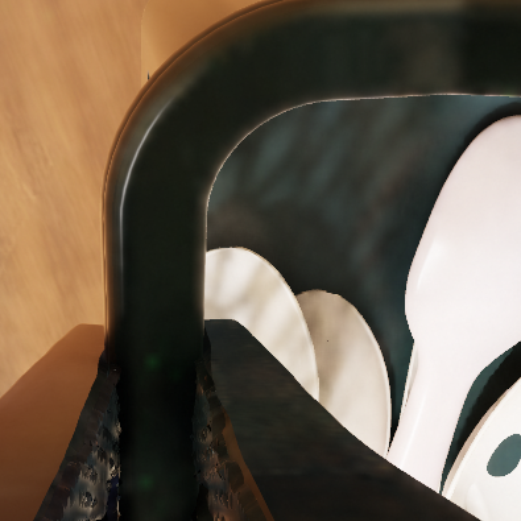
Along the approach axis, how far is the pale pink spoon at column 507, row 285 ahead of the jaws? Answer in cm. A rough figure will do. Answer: Approx. 6 centimetres.
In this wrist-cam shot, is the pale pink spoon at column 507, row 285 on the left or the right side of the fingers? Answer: Confirmed: right.
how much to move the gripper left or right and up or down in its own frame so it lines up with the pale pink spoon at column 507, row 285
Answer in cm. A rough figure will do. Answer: Move 7 centimetres right and 3 centimetres down.
